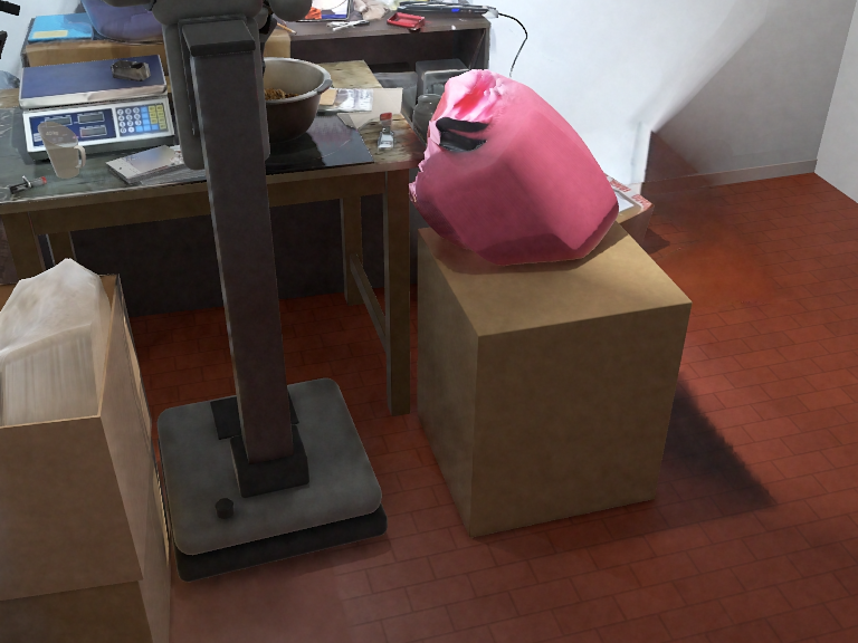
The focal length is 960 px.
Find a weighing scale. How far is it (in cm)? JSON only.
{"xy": [92, 77], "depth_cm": 229.6}
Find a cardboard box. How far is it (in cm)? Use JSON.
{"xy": [539, 374], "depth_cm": 209.3}
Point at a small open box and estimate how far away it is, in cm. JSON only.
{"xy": [127, 74], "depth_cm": 227.6}
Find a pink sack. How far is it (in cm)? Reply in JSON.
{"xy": [518, 193], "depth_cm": 209.7}
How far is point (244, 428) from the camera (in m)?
2.08
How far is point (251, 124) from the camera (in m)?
1.71
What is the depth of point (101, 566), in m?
1.71
